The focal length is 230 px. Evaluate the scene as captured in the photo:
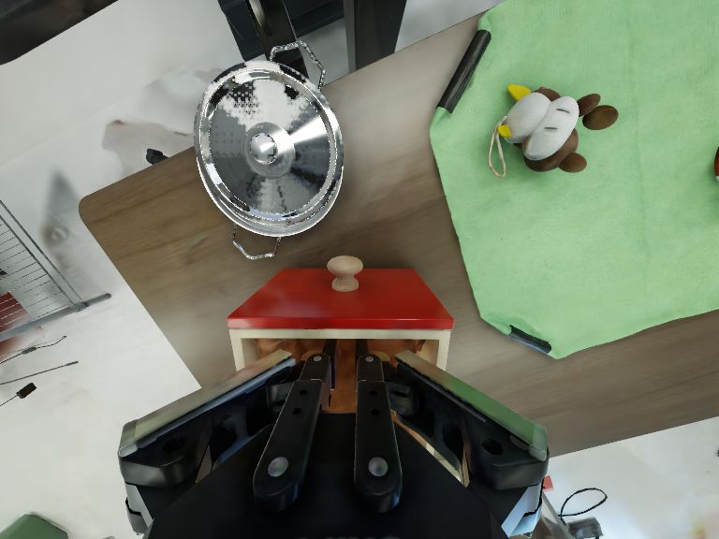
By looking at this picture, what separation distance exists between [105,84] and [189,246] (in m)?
1.097

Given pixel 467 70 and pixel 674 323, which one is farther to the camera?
pixel 674 323

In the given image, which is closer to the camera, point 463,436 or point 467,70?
point 463,436

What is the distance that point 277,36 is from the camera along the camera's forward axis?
0.146m

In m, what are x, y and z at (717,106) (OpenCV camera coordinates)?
(0.267, -0.122, 0.170)

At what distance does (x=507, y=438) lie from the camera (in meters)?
0.070

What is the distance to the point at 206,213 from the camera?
0.194 metres

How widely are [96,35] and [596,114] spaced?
52.48 inches

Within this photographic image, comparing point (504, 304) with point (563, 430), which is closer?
point (504, 304)

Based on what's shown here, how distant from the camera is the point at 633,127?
17.4 centimetres

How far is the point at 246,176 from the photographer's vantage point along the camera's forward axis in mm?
156

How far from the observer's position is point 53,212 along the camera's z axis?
897mm

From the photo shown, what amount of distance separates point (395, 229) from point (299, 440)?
164 millimetres

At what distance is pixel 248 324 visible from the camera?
114 mm

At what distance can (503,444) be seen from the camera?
68mm

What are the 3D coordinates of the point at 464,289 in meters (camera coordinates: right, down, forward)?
(0.099, 0.019, 0.213)

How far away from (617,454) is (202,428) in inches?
81.71

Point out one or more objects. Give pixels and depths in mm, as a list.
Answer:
- wooden box [281, 313]: 118 mm
- silver pot lid [240, 123]: 146 mm
